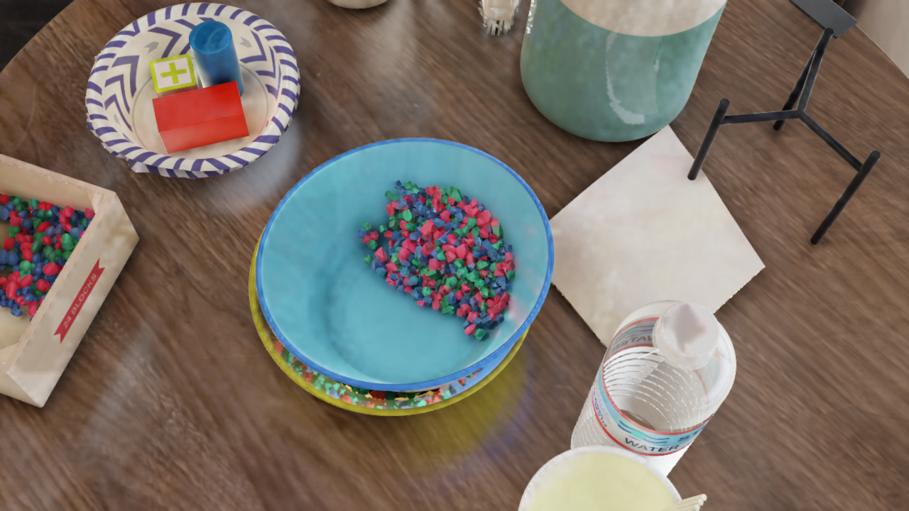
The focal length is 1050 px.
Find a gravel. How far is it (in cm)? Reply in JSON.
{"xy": [480, 265], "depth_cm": 65.8}
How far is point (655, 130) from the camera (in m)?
0.770
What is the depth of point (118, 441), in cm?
66.0
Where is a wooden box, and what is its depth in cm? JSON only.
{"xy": [53, 343], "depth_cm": 65.4}
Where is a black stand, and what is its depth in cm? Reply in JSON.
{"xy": [799, 113], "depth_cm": 67.7}
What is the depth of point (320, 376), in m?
0.647
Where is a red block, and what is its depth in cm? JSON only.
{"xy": [204, 116], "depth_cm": 73.4}
